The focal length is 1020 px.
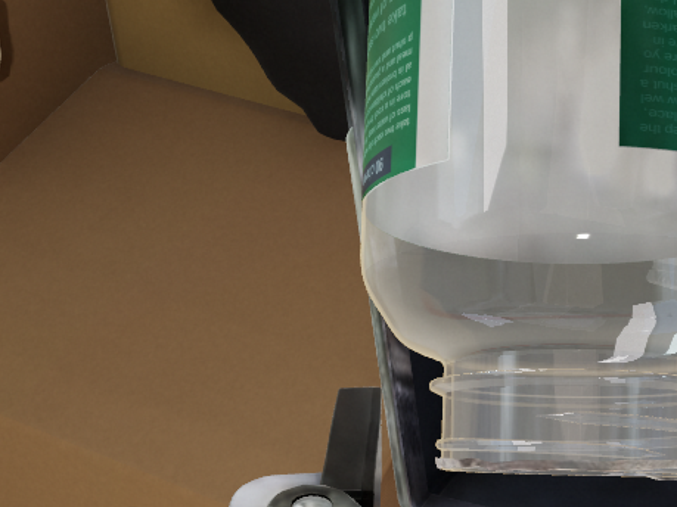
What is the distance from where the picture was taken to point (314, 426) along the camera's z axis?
2.705 feet

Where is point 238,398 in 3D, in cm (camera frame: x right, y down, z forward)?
(-8.3, 12.2, 85.9)

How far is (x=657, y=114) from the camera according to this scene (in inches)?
6.05

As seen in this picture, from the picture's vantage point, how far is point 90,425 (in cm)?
88.0

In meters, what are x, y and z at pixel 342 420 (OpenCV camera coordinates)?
(0.001, 0.025, 0.151)

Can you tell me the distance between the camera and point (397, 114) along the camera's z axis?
0.573ft

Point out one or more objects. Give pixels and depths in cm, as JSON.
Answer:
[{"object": "clear plastic jar", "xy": [654, 245], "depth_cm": 15.1}]

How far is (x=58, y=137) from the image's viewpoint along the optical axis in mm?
1141

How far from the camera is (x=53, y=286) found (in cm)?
98.8

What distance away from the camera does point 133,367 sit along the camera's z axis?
2.969 ft

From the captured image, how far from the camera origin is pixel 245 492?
13.6 cm
